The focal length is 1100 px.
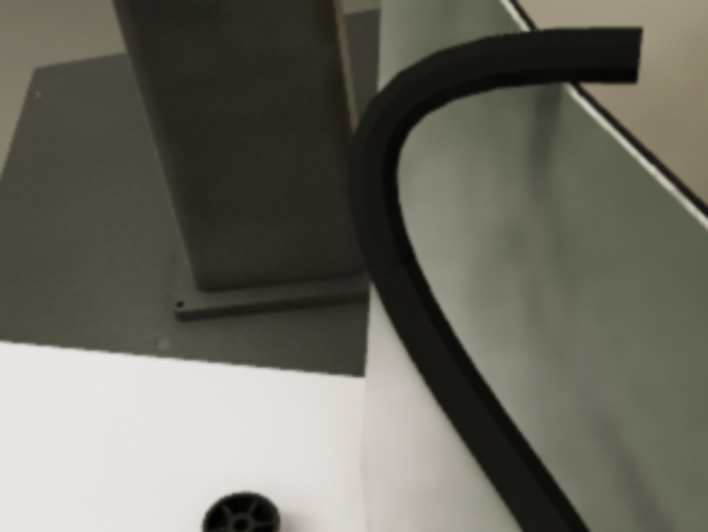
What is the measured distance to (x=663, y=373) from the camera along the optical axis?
0.291 ft

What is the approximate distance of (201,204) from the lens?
0.810m

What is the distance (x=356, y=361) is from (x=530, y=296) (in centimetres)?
70.7

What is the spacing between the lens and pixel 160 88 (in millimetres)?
743

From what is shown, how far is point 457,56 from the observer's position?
95 mm

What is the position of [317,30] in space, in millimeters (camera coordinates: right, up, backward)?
(-25, 150, -723)

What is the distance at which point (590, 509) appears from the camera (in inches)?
4.22

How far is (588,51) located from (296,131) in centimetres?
68.7

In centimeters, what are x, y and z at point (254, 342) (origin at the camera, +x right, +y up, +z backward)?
(-7.6, -5.8, -84.0)

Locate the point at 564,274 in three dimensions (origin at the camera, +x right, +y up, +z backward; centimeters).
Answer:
(1.8, -0.1, -10.2)

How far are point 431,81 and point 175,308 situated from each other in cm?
78.1

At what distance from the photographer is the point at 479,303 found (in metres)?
0.128

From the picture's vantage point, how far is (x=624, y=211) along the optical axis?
0.292 ft

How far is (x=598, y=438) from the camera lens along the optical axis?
0.337 ft

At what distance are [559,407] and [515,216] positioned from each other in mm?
19

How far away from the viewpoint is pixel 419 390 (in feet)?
0.580
